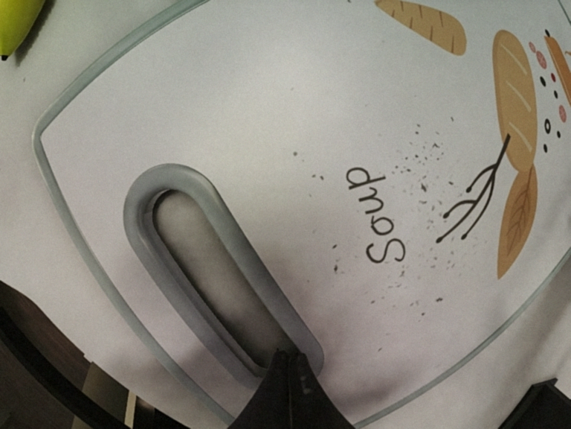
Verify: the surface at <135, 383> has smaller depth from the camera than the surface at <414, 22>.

No.

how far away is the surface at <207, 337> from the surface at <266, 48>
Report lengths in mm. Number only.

112

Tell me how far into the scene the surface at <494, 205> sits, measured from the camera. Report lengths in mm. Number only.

96

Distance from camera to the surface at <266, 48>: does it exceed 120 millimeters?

No.

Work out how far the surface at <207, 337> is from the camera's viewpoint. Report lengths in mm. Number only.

96

